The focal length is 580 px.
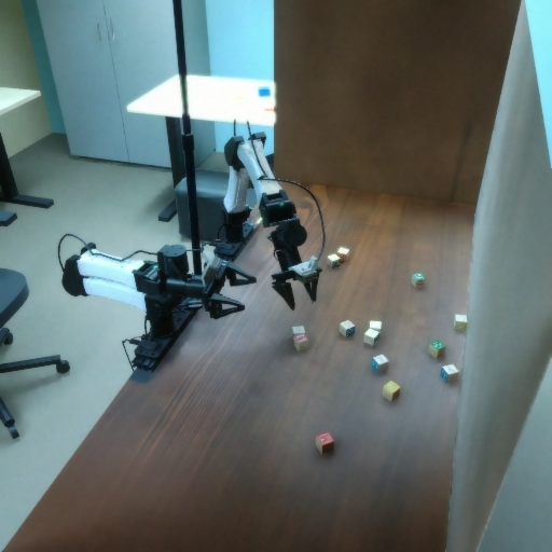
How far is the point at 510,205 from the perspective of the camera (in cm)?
109.1

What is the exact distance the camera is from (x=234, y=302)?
1.34m

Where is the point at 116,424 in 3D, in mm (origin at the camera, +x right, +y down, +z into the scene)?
(-366, 341, 1336)

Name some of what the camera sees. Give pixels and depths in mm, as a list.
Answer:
- block [321, 443]: 1248 mm

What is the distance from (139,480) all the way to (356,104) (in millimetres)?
1520

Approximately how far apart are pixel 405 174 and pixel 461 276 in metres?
0.57

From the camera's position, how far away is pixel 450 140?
6.867 feet

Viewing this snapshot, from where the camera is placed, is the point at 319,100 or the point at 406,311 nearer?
the point at 406,311

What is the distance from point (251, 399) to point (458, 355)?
1.822 feet

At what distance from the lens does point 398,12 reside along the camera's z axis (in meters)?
1.93

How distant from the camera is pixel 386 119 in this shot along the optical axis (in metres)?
2.13

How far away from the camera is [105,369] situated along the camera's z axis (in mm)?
2544

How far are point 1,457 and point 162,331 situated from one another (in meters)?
1.11

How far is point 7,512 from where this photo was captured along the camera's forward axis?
1.98 metres

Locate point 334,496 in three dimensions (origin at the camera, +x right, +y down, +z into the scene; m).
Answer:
(0.119, 0.447, 1.176)

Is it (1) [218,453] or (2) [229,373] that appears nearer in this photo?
(1) [218,453]

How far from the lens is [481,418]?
0.95 m

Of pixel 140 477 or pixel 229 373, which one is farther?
pixel 229 373
